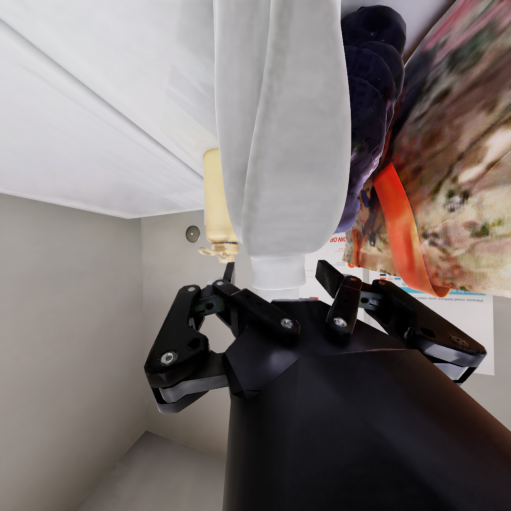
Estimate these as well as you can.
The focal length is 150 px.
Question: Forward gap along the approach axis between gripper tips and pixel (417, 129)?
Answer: Pixel (417, 129) is 3.1 centimetres ahead.

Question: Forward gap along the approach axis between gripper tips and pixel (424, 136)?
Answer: Pixel (424, 136) is 2.1 centimetres ahead.

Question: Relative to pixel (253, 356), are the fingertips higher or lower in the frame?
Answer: The fingertips are higher in the frame.

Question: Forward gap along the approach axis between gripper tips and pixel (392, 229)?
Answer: Pixel (392, 229) is 7.1 centimetres ahead.

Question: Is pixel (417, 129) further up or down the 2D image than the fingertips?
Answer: Pixel (417, 129) is further up in the 2D image.

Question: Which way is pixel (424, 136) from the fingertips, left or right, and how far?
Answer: Estimate: 15.0 centimetres to the right.

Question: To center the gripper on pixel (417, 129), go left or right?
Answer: Pixel (417, 129)? right.

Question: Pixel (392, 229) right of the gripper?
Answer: Yes.

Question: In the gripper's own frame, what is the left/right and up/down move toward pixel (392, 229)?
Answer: Go 20.2 centimetres to the right and 2.0 centimetres up.

